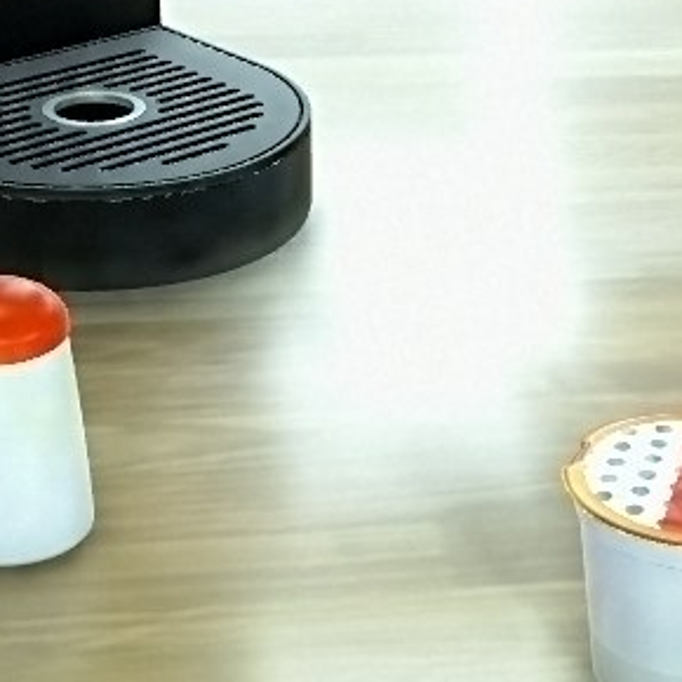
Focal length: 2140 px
> What's the distance to the drip tray at x=222, y=130 from the camera position in millimeters?
585 millimeters
> Which of the spot at pixel x=41, y=619 or the spot at pixel x=603, y=201 is the shorter distance from the camera?
The spot at pixel x=41, y=619
> How far away from the viewer does the spot at pixel x=118, y=497 sit in millimeters?
467 millimeters
> which one closer to camera, the spot at pixel x=504, y=502 or the spot at pixel x=196, y=177?
The spot at pixel x=504, y=502
> Given 1400 millimeters, is the spot at pixel x=445, y=85 nearer the camera than that?
Yes
> How far from the spot at pixel x=196, y=177 is the spot at pixel x=504, y=502 in millimeters?
139 millimeters
> how far away is the spot at pixel x=229, y=215 from the camera in this shot
Measure in millimeters.
563 millimeters
